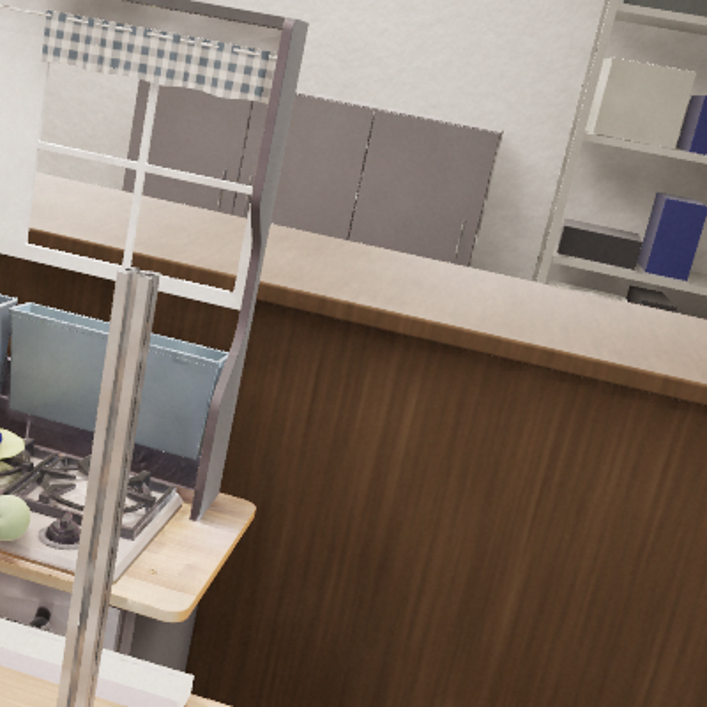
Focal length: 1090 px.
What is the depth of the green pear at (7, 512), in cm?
99.5
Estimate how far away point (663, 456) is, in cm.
124.6
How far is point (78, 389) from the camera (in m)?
1.22
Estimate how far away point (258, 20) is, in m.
1.08
